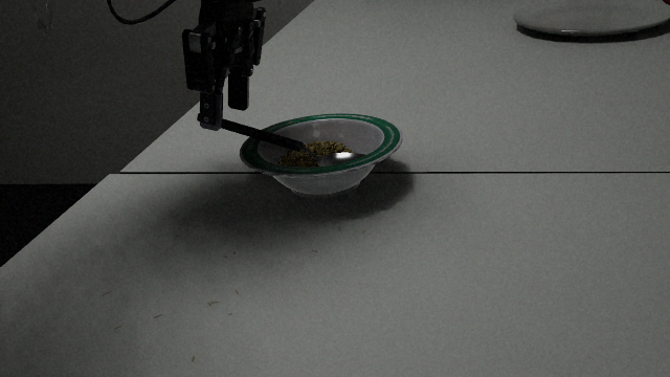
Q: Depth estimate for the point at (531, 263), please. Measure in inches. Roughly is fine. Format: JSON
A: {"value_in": 22}
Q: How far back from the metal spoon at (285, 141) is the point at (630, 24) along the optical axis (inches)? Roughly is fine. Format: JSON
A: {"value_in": 18}
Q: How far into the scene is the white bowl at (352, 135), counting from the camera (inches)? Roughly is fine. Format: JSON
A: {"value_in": 30}
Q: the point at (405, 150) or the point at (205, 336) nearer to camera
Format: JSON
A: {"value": "point at (205, 336)"}
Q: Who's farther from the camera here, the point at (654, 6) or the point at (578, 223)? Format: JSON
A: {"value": "point at (654, 6)"}
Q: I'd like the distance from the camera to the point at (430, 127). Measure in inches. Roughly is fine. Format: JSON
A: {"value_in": 33}
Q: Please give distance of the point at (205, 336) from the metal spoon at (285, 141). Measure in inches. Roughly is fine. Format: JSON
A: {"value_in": 10}
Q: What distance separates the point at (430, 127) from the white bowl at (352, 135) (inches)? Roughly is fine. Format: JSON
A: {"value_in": 5}
